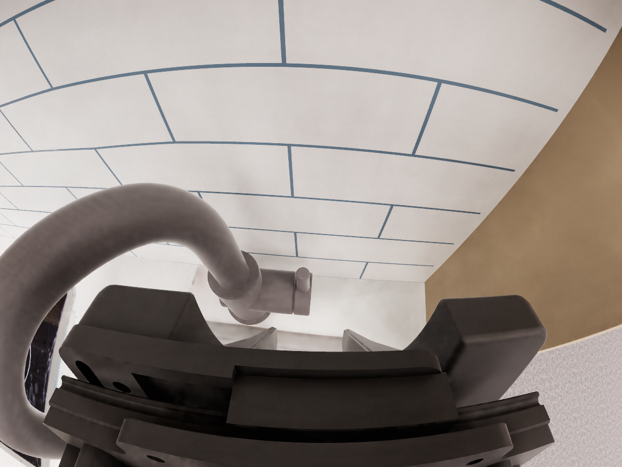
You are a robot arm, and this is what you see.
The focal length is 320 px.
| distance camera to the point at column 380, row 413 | 0.034 metres |
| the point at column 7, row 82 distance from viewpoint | 0.083 metres |
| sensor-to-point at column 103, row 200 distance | 0.073 metres |
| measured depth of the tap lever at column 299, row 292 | 0.193 metres |
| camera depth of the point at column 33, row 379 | 0.193 metres |
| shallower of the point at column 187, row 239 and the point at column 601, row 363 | the point at column 187, row 239 |
